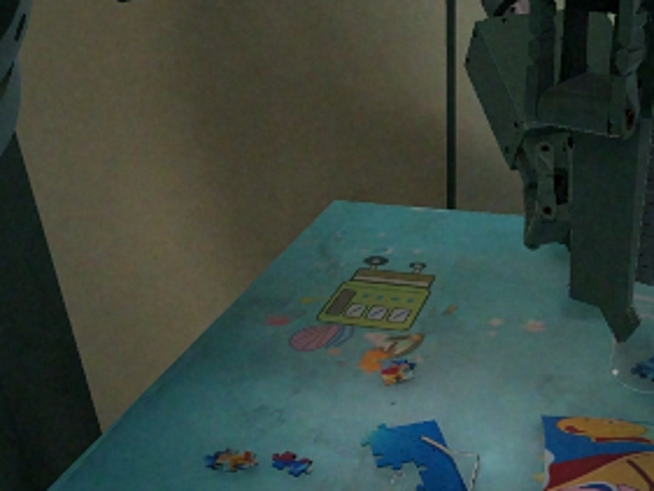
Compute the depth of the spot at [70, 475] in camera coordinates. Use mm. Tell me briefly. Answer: The camera is separated from the spot at [70, 475] by 449 mm.
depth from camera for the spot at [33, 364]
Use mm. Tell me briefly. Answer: The camera sees the spot at [33, 364] at a depth of 606 mm.
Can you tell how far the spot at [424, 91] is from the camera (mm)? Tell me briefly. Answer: Along the camera's viewing axis, the spot at [424, 91] is 1050 mm out.
